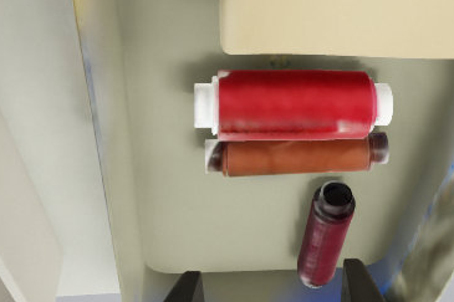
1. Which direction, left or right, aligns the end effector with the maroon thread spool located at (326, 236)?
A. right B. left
A
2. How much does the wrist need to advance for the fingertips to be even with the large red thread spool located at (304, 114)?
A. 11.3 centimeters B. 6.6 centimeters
B
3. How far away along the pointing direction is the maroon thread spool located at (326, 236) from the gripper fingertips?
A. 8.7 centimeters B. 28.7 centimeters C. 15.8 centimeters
A
